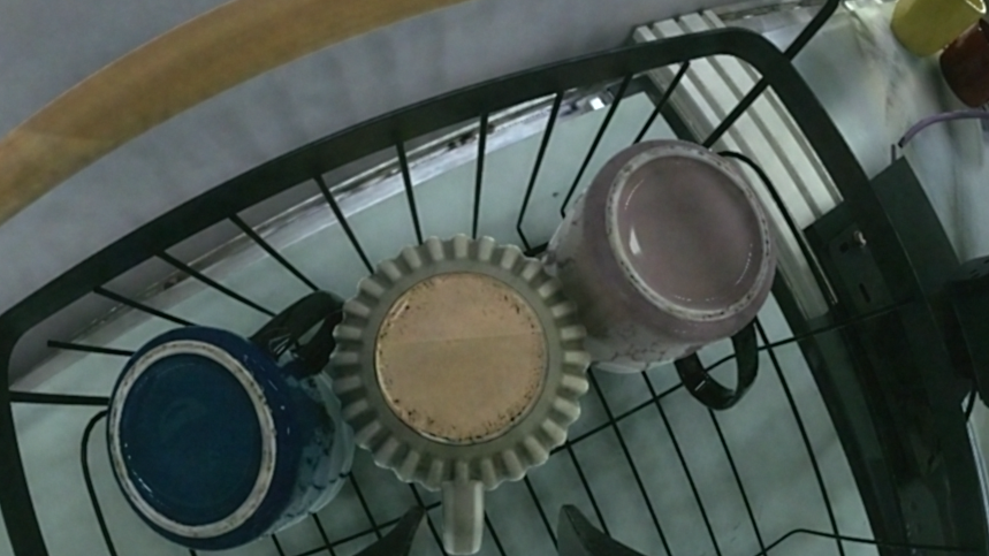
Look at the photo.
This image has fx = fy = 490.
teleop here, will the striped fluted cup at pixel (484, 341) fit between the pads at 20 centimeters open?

Yep

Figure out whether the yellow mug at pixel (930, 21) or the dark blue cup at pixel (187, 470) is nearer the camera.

The dark blue cup

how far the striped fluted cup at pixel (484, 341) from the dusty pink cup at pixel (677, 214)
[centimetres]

8.6 centimeters

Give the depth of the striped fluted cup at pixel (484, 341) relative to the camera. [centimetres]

16.4 centimeters

